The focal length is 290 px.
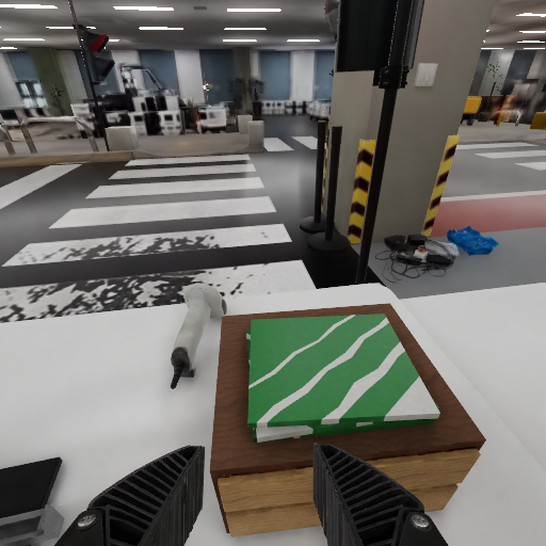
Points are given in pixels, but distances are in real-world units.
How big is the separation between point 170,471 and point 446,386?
0.257 meters

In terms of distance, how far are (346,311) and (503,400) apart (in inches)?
11.91

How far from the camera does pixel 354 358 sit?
0.905 feet

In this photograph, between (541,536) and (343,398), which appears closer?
(343,398)

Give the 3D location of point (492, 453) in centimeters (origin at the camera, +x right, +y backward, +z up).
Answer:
(25.2, -33.7, -20.8)

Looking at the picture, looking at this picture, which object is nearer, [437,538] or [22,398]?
[437,538]

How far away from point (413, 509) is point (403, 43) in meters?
1.454

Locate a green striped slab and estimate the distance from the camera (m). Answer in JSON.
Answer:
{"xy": [322, 389], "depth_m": 0.248}

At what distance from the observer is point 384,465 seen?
0.226 meters

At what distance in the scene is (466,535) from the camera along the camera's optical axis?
10.87 inches

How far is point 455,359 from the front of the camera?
19.99 inches

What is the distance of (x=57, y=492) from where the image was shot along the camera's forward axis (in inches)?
12.33

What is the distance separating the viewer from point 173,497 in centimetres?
10.1

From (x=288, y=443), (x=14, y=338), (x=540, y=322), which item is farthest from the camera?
(x=540, y=322)

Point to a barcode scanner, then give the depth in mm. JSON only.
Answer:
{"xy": [188, 342], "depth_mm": 423}

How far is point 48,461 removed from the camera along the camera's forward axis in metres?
0.329

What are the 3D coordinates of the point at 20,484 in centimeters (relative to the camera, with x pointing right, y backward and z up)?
(-26.6, -31.0, -22.3)

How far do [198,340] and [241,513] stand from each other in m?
0.240

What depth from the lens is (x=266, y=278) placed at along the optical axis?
203.5cm
